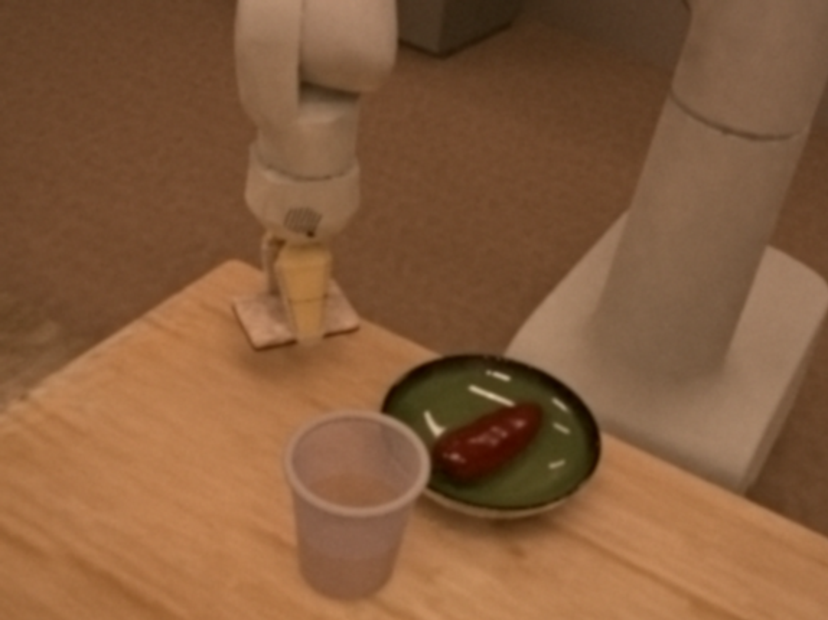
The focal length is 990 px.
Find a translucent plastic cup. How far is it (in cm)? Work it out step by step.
Location: (377, 465)
Edges: (347, 409), (376, 592)
Apparent size = sqrt((376 - 347)^2 + (592 - 409)^2) = 185 px
Physical size: about 14.4 cm
Distance from the camera = focal length * physical size / apparent size = 990 * 14.4 / 185 = 77.1 cm
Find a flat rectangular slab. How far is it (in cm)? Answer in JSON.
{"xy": [273, 329], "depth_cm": 90.5}
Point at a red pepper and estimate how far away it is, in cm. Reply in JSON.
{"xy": [473, 439], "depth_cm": 86.6}
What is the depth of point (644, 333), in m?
1.19
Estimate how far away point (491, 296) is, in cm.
186.4
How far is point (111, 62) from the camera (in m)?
2.41
